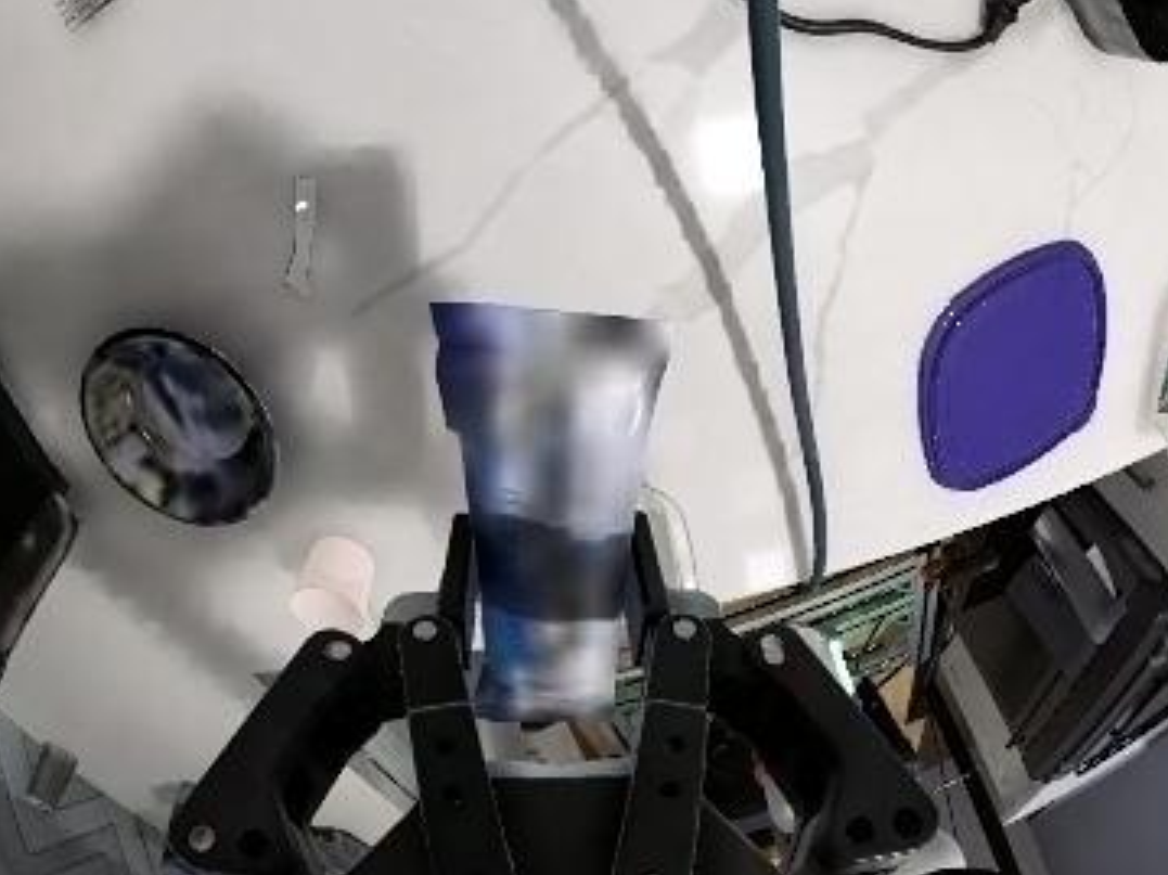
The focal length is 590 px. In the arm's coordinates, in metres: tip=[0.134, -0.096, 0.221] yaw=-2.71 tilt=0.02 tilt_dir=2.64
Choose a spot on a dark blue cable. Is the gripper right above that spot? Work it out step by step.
Dark blue cable: pixel (769, 86)
Where the gripper would land: (538, 322)
Error right in the picture ≈ 0.062 m
Error up in the picture ≈ 0.119 m
Picture right, in the arm's axes = (cos(yaw), sin(yaw)) = (cos(-2.71), sin(-2.71)) = (-0.908, -0.418)
Picture up, in the arm's axes = (-sin(yaw), cos(yaw)) = (0.418, -0.908)
Move = error right × picture right + error up × picture up = 0.062 × (-0.908, -0.418) + 0.119 × (0.418, -0.908) = (-0.007, -0.134) m
New position = tip + move = (0.134, -0.096) + (-0.007, -0.134) = (0.127, -0.230) m
Length of the move = √((-0.007)² + (-0.134)²) = 0.134 m
Lined up (within 0.02 m)? 0.134 ≥ 0.02, so no
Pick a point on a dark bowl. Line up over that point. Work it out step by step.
Dark bowl: pixel (154, 388)
Where the gripper would land: (538, 322)
Error right in the picture ≈ -0.226 m
Error up in the picture ≈ -0.029 m
Picture right, in the arm's axes = (cos(yaw), sin(yaw)) = (cos(-2.71), sin(-2.71)) = (-0.908, -0.418)
Picture up, in the arm's axes = (-sin(yaw), cos(yaw)) = (0.418, -0.908)
Move = error right × picture right + error up × picture up = -0.226 × (-0.908, -0.418) + (-0.029) × (0.418, -0.908) = (0.193, 0.121) m
New position = tip + move = (0.134, -0.096) + (0.193, 0.121) = (0.327, 0.025) m
Length of the move = √(0.193² + 0.121²) = 0.228 m
Already lined up (within 0.02 m)? 0.228 ≥ 0.02, so no
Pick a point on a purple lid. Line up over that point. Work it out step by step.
Purple lid: pixel (997, 385)
Where the gripper would land: (538, 322)
Error right in the picture ≈ 0.299 m
Error up in the picture ≈ -0.028 m
Picture right, in the arm's axes = (cos(yaw), sin(yaw)) = (cos(-2.71), sin(-2.71)) = (-0.908, -0.418)
Picture up, in the arm's axes = (-sin(yaw), cos(yaw)) = (0.418, -0.908)
Move = error right × picture right + error up × picture up = 0.299 × (-0.908, -0.418) + (-0.028) × (0.418, -0.908) = (-0.283, -0.100) m
New position = tip + move = (0.134, -0.096) + (-0.283, -0.100) = (-0.149, -0.196) m
Length of the move = √((-0.283)² + (-0.100)²) = 0.300 m
Already lined up (within 0.02 m)? 0.300 ≥ 0.02, so no
